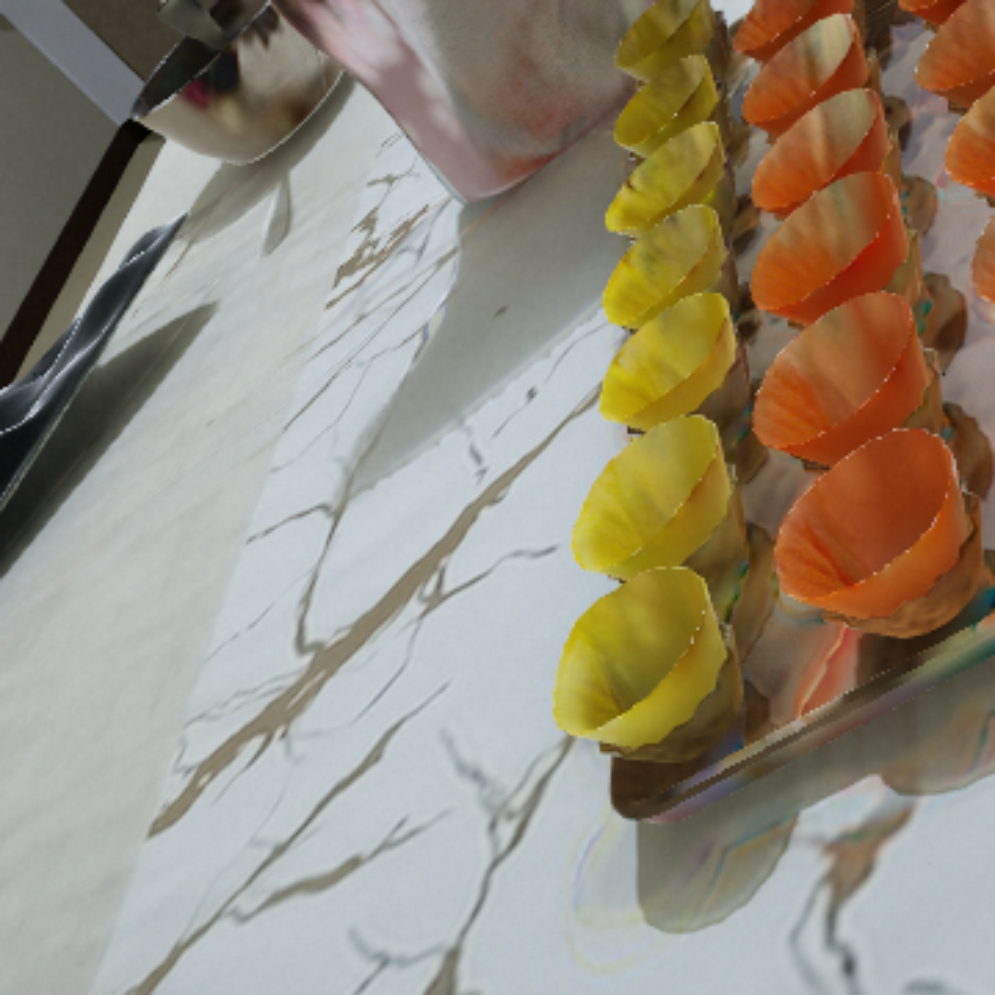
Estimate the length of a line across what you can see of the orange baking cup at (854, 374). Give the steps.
True span ~ 4.1 cm
Edge pixels: (755, 433), (917, 338)
Span in pixels = sqrt((917 - 755)**2 + (433 - 338)**2) = 188 px
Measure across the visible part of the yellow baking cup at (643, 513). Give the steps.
True span ~ 4.3 cm
Edge pixels: (581, 569), (721, 444)
Span in pixels = sqrt((721 - 581)**2 + (569 - 444)**2) = 188 px
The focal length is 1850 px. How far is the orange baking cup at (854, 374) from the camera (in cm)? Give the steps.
Depth = focal length * true span / span in pixels = 1850 * 4.1 / 188 = 40.3 cm
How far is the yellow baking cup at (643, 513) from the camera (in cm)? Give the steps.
Depth = focal length * true span / span in pixels = 1850 * 4.3 / 188 = 42.3 cm
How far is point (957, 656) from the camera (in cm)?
35.1
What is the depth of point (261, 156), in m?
1.036
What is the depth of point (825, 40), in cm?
54.1
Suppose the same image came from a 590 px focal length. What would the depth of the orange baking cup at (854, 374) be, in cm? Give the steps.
Depth = focal length * true span / span in pixels = 590 * 4.1 / 188 = 12.9 cm
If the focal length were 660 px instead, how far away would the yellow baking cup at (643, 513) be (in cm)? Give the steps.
Depth = focal length * true span / span in pixels = 660 * 4.3 / 188 = 15.1 cm
